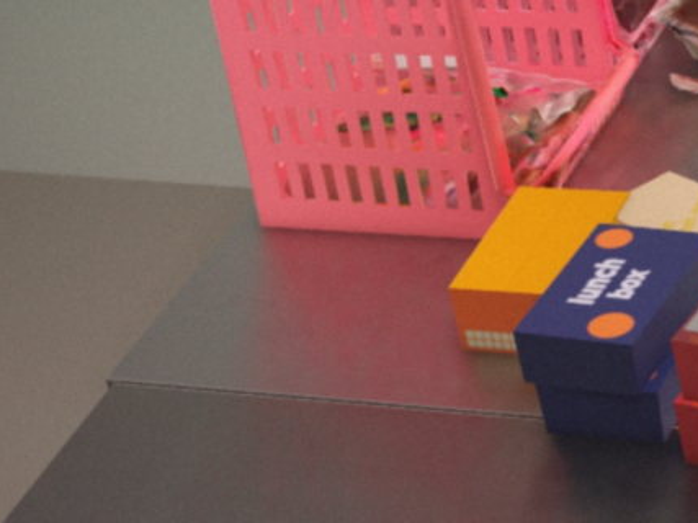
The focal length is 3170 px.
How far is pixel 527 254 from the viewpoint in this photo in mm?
2831

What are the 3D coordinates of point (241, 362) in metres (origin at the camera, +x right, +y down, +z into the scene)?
(-0.099, 0.092, 2.892)

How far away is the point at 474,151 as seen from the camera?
116.26 inches

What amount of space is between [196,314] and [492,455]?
16.27 inches

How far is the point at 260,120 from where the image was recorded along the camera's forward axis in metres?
3.036

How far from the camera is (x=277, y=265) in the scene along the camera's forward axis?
3034mm

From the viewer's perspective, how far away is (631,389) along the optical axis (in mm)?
2626

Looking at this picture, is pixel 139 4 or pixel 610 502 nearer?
pixel 610 502

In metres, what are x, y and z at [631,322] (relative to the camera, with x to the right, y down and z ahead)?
(0.235, 0.051, 2.628)

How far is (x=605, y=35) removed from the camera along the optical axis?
10.398ft

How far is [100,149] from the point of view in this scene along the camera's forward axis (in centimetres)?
495.7

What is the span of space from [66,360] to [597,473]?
1.979 meters

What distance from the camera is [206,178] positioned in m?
4.894

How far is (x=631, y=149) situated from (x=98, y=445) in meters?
0.639

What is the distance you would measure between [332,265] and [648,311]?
46.1 cm

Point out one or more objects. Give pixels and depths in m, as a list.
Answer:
- pink storage container [517,146]: 3.074 m
- navy meal box [599,415]: 2.665 m

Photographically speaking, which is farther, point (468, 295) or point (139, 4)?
point (139, 4)

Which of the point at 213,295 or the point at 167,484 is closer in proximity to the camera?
the point at 167,484
